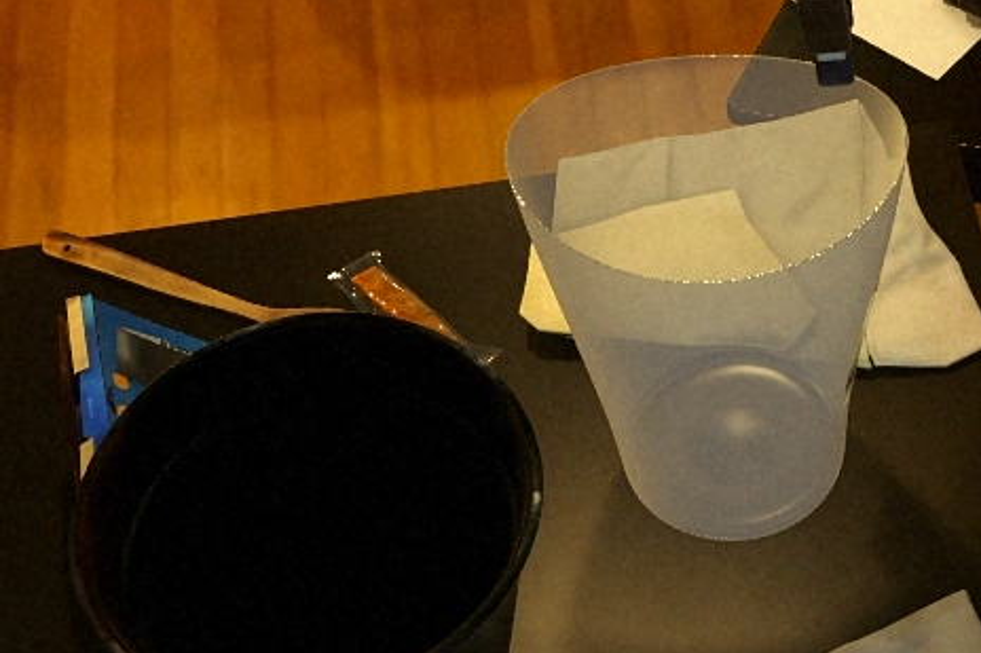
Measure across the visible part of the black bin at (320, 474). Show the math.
Real size ~ 28.0 cm
Edges: (76, 499), (543, 499)
Size in the image = 543 - 76 = 467 px
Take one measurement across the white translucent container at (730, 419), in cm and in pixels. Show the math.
Real size ~ 21.9 cm
Edges: (537, 252), (866, 323)
Size in the image = sqrt((866 - 537)**2 + (323 - 252)**2) = 337 px
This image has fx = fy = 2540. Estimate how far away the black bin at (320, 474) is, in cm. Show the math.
Distance from the camera = focal length * real size / size in the image = 2540 * 28.0 / 467 = 152.3 cm
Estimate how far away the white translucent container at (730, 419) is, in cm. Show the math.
Distance from the camera = focal length * real size / size in the image = 2540 * 21.9 / 337 = 165.1 cm
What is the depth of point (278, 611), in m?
1.709
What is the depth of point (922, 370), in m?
1.866
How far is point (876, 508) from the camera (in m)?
1.791
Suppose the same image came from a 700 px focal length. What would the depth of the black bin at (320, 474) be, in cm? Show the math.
Distance from the camera = focal length * real size / size in the image = 700 * 28.0 / 467 = 42.0 cm
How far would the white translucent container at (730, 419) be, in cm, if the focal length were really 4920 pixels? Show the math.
Distance from the camera = focal length * real size / size in the image = 4920 * 21.9 / 337 = 319.7 cm
